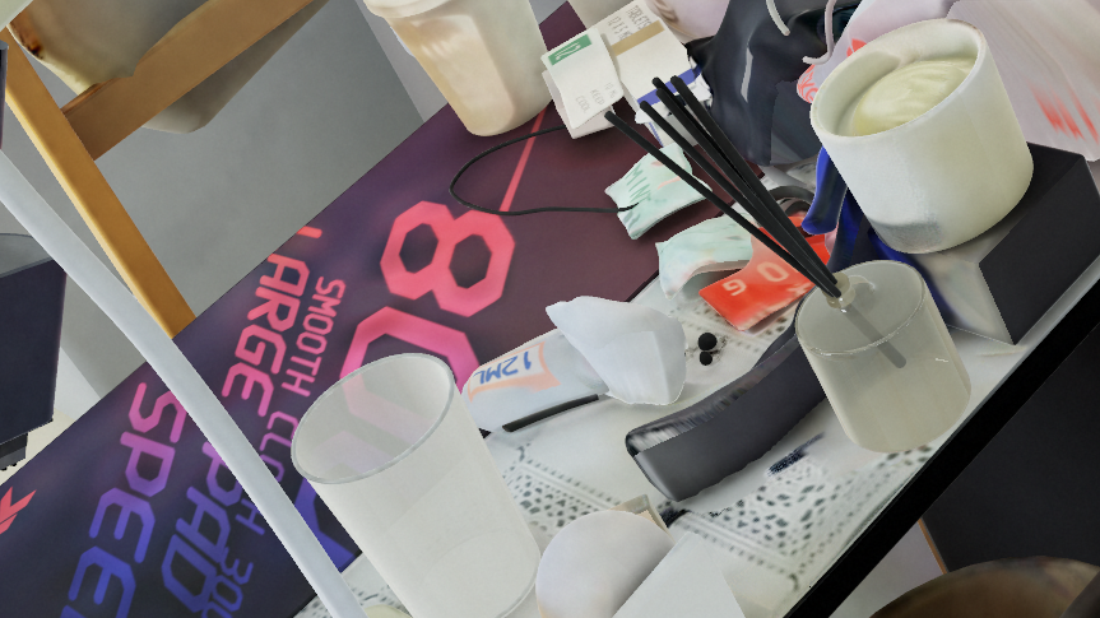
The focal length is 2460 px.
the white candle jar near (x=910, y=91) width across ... 87 millimeters
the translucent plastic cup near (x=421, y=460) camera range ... 1133 millimeters
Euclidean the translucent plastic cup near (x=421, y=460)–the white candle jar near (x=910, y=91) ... 290 millimeters
